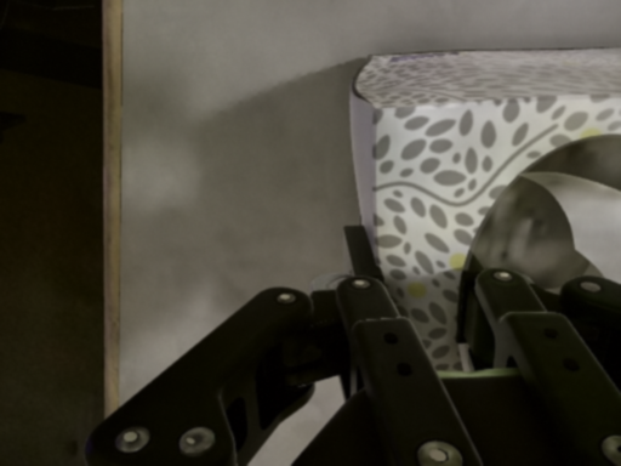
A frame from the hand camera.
<question>Say the depth of the surface at (157, 447).</question>
<answer>7.9 cm</answer>
<question>At what distance from the camera does the surface at (302, 282) appear?</question>
<answer>30.4 cm</answer>
<question>How much distance separates the camera from the surface at (513, 397)?</question>
<answer>9.0 cm</answer>
<question>Distance of the surface at (593, 358) from the lens?</question>
<answer>8.9 cm</answer>
<question>Range to the surface at (182, 316)?</question>
<answer>32.0 cm</answer>
<question>Let me know the depth of the surface at (64, 44).</question>
<answer>88.5 cm</answer>
<question>Tell me how far into the scene the surface at (465, 163) sits, measured from the camera.</question>
<answer>12.5 cm</answer>
